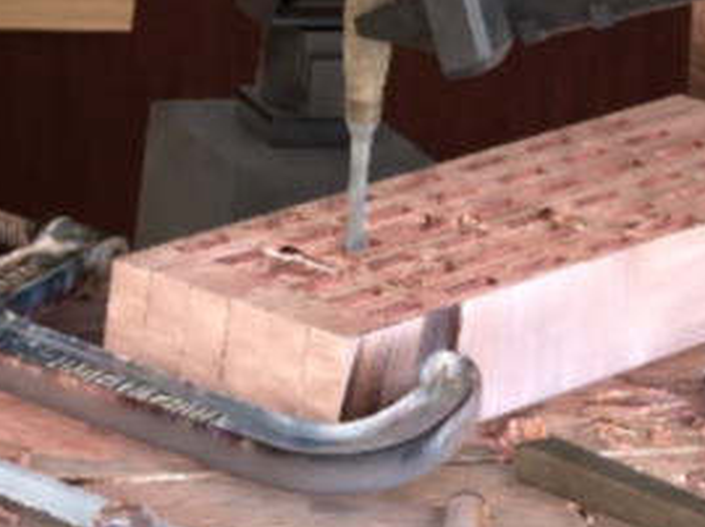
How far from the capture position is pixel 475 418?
3119 millimetres

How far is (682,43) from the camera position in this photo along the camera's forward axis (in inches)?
177.18

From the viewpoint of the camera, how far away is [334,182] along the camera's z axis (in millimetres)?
3630

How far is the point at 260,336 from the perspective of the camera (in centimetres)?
310.3

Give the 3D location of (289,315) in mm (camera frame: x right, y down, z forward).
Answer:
(-33, 28, 3094)

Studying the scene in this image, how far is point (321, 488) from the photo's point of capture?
3.05 metres

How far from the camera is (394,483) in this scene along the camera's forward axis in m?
3.06

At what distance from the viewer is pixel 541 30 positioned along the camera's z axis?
10.268 feet

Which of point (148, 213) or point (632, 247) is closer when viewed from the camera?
point (632, 247)

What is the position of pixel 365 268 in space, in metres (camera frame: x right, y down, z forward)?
(0.007, 0.003, 3.183)

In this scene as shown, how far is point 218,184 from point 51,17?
0.59 m

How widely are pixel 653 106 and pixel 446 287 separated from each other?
422 millimetres

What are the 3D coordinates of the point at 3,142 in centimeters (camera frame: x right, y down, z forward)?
(-25.3, -8.7, 425.4)

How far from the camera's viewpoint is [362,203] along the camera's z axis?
3213 mm

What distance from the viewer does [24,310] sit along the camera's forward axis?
10.564 feet

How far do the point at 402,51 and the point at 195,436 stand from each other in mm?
1342

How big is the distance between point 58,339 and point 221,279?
0.10 m

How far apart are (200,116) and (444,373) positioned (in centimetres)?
59.5

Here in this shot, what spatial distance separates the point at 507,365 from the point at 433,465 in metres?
0.14
